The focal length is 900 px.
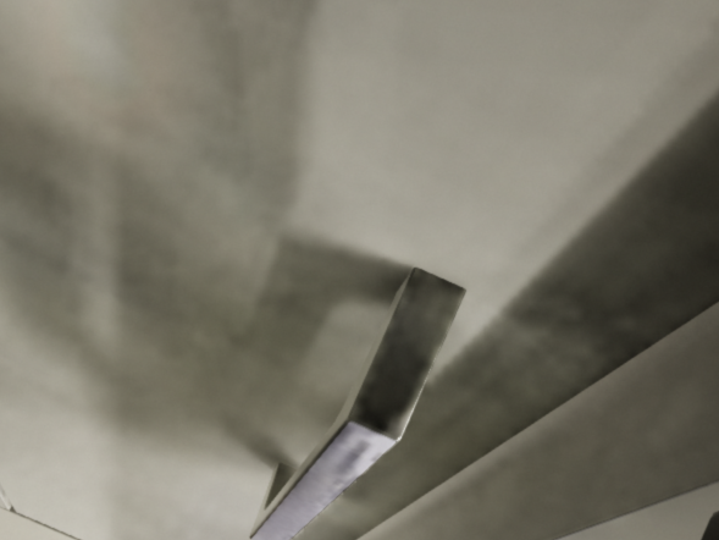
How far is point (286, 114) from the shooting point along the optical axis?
144 mm

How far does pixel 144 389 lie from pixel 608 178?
203mm

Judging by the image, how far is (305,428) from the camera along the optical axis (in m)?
0.271

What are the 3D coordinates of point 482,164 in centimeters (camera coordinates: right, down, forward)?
(1.9, -1.6, 13.8)

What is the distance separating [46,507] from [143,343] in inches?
15.34

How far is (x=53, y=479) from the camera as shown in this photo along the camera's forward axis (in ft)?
1.627

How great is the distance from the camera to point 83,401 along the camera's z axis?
1.097ft

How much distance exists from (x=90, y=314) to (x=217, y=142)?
0.374 ft

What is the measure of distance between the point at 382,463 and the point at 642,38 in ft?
0.621

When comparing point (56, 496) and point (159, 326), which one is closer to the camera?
point (159, 326)

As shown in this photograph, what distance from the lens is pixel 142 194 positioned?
0.183 meters

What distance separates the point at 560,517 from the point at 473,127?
0.284ft

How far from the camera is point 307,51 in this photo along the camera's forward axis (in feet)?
0.427

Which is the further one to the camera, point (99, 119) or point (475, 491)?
point (475, 491)

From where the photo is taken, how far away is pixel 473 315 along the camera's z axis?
178 mm

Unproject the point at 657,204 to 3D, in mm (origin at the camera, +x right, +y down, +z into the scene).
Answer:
(43, -10, 132)

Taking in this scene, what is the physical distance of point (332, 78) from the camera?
0.133 metres

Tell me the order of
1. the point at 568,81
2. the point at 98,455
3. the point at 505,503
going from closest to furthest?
the point at 568,81 < the point at 505,503 < the point at 98,455

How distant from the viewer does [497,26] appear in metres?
0.114

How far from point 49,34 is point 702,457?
0.405 feet

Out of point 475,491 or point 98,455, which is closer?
point 475,491

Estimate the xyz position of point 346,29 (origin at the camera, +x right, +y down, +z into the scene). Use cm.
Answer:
(-0.2, -3.3, 12.4)

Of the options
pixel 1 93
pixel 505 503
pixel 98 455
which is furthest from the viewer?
pixel 98 455
